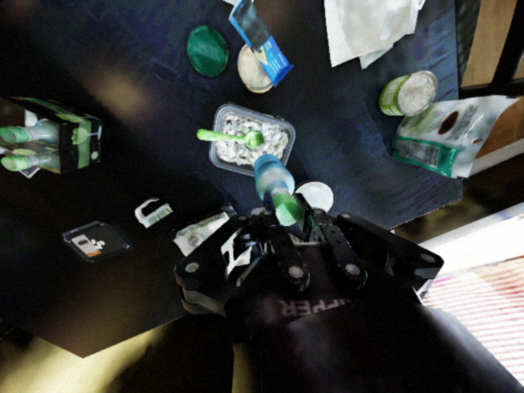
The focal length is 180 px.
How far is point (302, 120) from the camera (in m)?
0.453
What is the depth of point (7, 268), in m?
0.620
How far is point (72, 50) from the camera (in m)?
0.375
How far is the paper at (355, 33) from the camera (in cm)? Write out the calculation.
Physical size: about 15.8 cm
Opposite edges: (327, 33), (405, 33)
Size in the image = 405 - 327 = 78 px
Depth = focal length * physical size / size in the image = 180 * 15.8 / 78 = 36.5 cm
